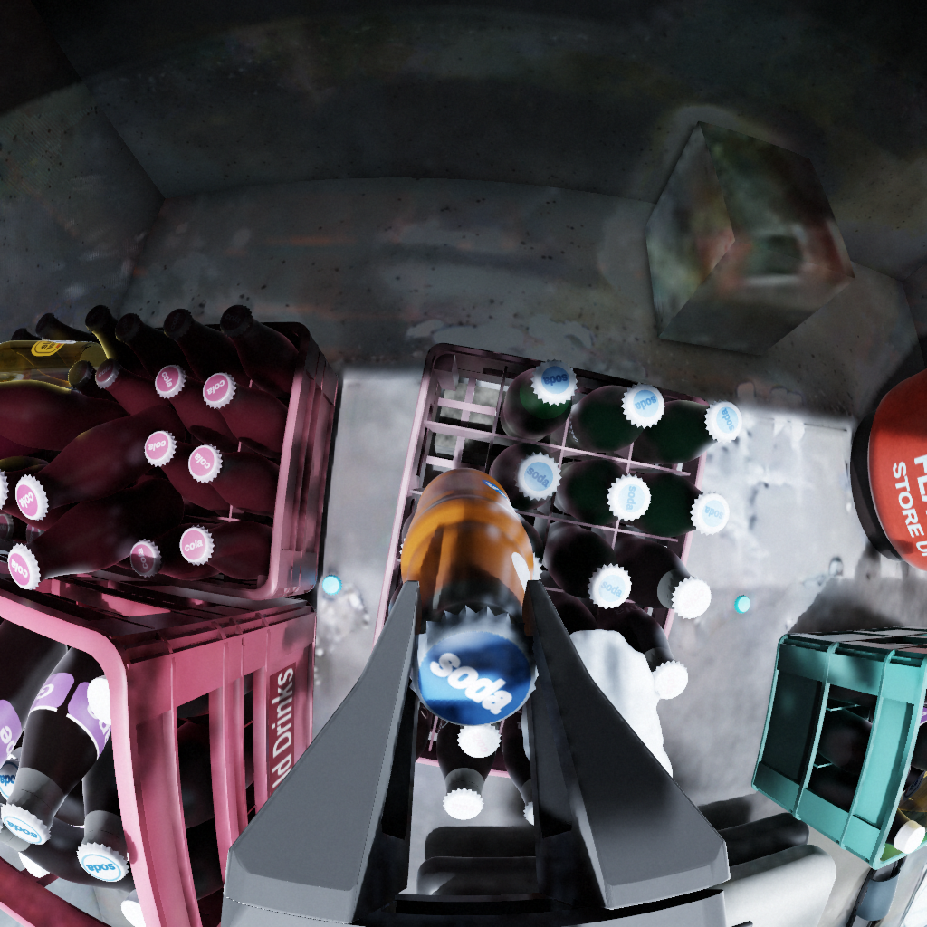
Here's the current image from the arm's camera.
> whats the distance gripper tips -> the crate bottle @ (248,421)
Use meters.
I estimate 0.329 m.
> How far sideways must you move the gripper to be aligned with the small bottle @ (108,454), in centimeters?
25.9 cm left, roughly.
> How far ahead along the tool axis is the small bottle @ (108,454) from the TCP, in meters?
Around 0.146 m to go.
